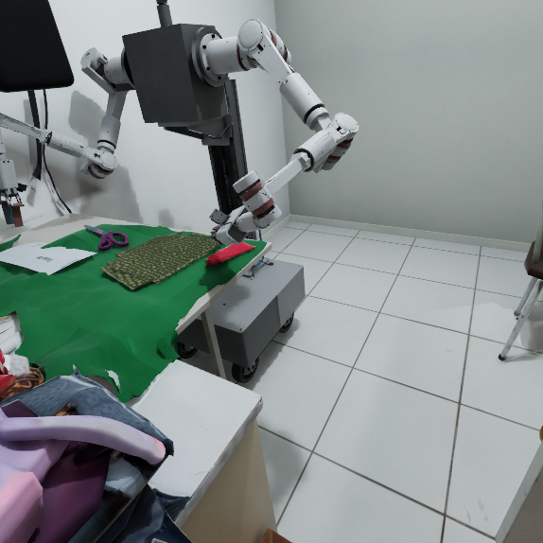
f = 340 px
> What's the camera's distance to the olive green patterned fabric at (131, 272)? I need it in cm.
About 90.4 centimeters.
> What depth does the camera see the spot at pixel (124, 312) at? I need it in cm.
About 73.3 centimeters.
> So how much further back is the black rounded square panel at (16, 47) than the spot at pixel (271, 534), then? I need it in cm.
About 41.7 centimeters.
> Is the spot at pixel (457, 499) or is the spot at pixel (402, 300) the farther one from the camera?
The spot at pixel (402, 300).
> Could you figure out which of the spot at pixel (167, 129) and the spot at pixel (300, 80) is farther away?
The spot at pixel (167, 129).
